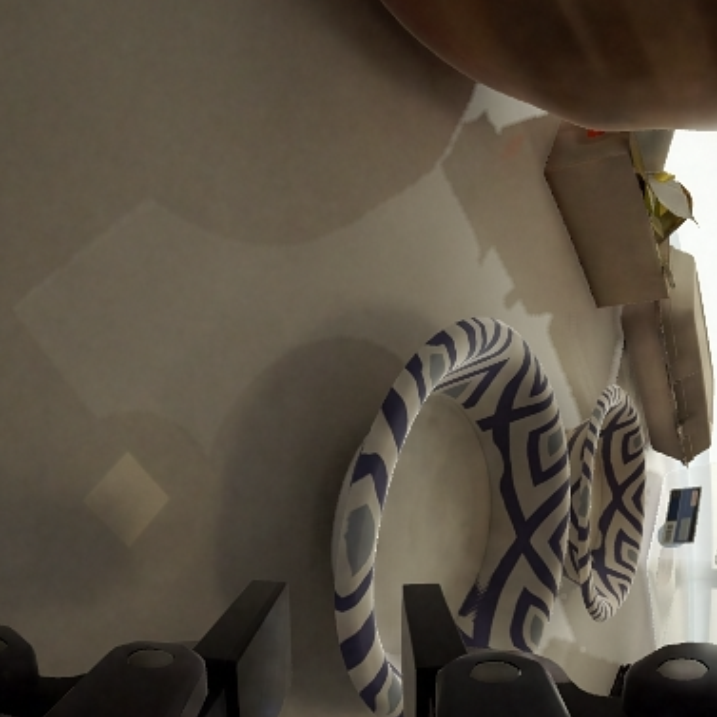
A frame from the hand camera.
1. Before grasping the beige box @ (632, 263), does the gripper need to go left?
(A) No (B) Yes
(A) No
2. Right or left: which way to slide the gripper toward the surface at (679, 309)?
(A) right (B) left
(A) right
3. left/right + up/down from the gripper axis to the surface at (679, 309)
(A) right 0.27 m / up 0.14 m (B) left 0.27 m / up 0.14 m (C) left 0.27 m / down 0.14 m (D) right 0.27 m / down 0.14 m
(A) right 0.27 m / up 0.14 m
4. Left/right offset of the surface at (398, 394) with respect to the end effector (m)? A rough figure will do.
right 0.01 m
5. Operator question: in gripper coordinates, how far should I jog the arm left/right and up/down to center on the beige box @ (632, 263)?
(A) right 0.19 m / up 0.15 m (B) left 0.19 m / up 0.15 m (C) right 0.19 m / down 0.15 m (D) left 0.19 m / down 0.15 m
(A) right 0.19 m / up 0.15 m
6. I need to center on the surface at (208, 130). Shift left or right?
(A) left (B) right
(A) left
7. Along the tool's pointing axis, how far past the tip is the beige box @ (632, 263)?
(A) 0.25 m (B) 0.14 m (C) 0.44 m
(A) 0.25 m
